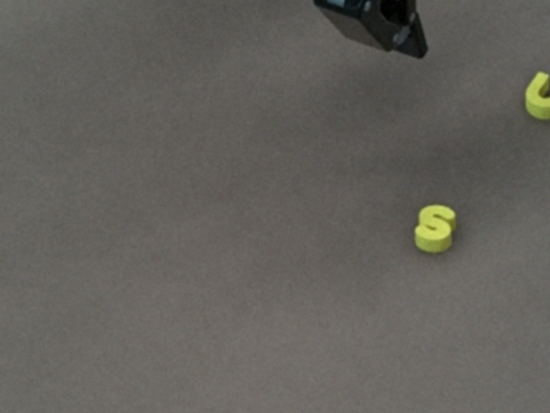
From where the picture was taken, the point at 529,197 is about 123cm away.
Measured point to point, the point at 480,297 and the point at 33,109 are 30cm apart.
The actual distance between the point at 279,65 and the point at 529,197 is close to 18cm.
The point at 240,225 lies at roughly 124cm from the camera.
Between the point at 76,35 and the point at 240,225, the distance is 19cm.
